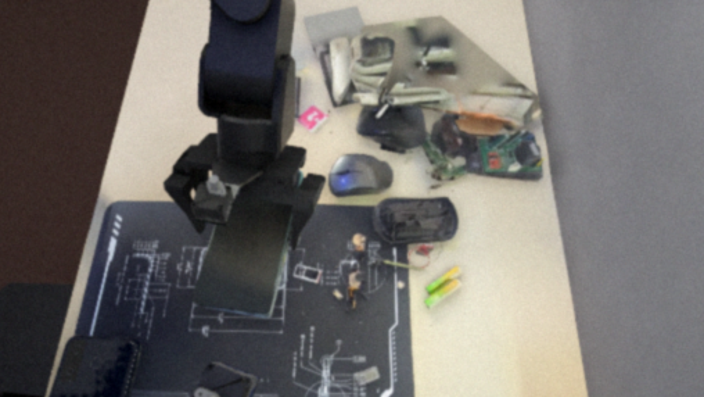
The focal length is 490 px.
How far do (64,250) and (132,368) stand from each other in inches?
39.65

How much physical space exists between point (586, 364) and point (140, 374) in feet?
1.462

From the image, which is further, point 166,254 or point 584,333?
point 166,254

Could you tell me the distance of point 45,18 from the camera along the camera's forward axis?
5.486ft

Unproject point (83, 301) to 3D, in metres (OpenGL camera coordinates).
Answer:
(-0.283, -0.109, -0.521)

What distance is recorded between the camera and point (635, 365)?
412 mm

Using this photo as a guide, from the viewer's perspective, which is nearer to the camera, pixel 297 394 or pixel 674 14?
pixel 674 14

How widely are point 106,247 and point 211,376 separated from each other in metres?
0.353

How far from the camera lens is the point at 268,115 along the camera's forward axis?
43.3 cm

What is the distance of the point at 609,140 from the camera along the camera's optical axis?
46.5 cm

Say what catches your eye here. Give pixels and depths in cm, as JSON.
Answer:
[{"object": "small grey rectangle", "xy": [365, 375], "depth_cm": 49.1}, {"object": "green circuit board", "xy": [513, 150], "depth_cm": 58.9}, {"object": "grey computer mouse", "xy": [366, 181], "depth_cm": 55.7}]

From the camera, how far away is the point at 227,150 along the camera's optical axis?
0.445 metres

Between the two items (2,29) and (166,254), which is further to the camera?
(2,29)

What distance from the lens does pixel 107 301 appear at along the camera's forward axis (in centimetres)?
52.2

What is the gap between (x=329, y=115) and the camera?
628 millimetres

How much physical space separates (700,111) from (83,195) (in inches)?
57.07

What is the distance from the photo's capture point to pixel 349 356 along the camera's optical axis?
50.1cm

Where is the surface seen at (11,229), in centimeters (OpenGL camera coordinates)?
(-92.7, -8.5, -134.6)
